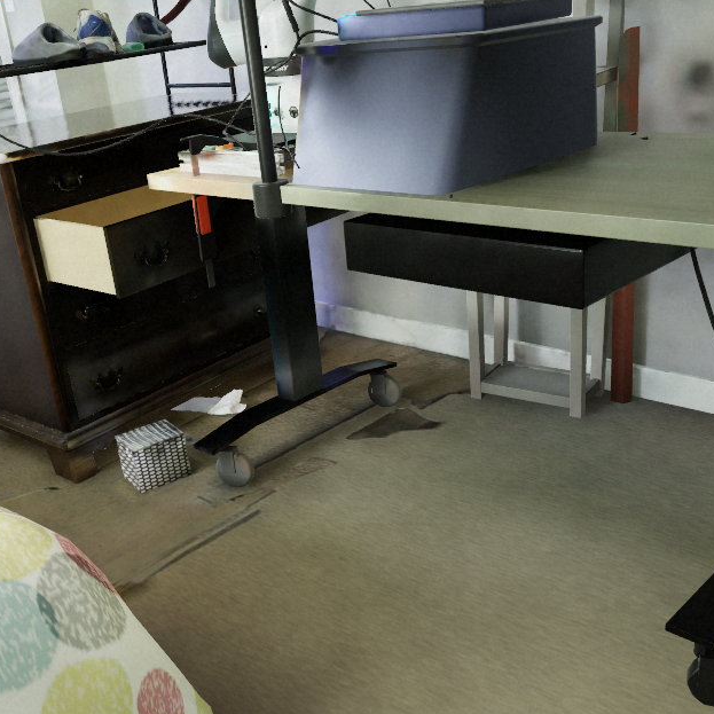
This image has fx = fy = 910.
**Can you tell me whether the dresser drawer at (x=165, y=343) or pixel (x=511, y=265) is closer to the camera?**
The nearer one is pixel (x=511, y=265).

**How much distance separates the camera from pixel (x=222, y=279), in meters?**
Close to 2.46 metres.

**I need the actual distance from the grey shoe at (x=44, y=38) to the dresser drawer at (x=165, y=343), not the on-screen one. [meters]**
roughly 0.78 metres

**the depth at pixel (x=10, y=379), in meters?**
Close to 2.23 metres.

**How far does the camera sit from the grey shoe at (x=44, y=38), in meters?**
The camera is 2.12 metres from the grey shoe at (x=44, y=38).

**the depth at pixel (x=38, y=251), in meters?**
It's about 2.00 metres away.

